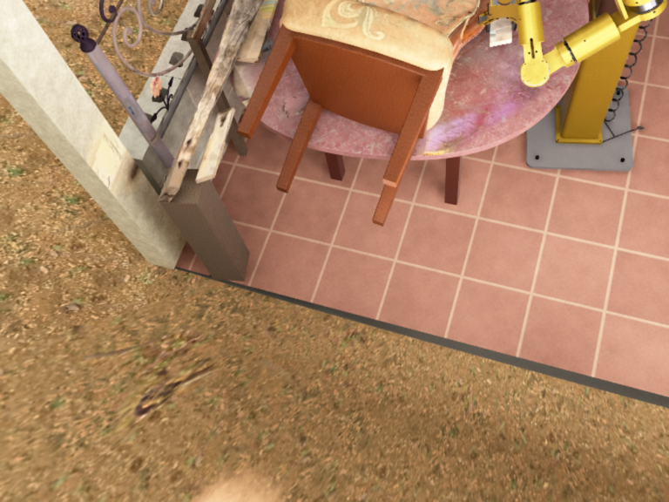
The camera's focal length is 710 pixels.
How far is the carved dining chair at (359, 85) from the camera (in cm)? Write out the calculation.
True span ≈ 54.4 cm
Endpoints: (270, 52), (439, 116)
Span in pixels = √((439 - 270)² + (116 - 52)²) = 181 px
Distance = focal length · true span / span in pixels = 710 · 54.4 / 181 = 213.4 cm
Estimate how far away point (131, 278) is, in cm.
313.2
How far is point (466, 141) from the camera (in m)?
2.273
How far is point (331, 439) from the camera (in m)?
2.778
